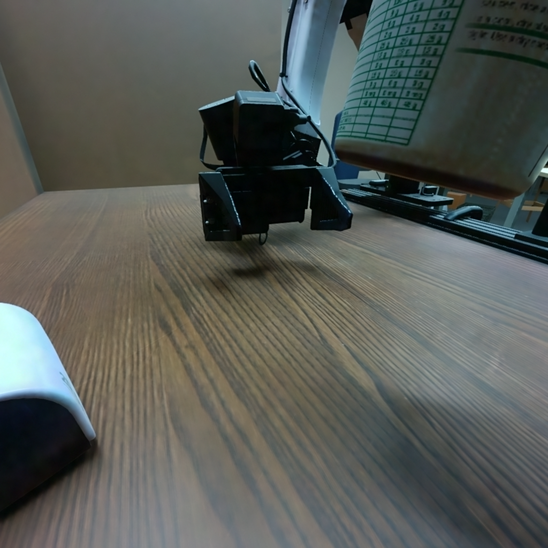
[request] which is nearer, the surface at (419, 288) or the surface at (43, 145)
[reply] the surface at (419, 288)
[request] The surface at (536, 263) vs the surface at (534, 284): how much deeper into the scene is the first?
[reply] approx. 56 millimeters
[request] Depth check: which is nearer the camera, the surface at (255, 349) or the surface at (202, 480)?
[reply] the surface at (202, 480)
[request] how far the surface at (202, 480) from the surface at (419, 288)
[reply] approx. 276 millimeters
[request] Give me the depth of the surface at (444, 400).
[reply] approx. 173 millimeters
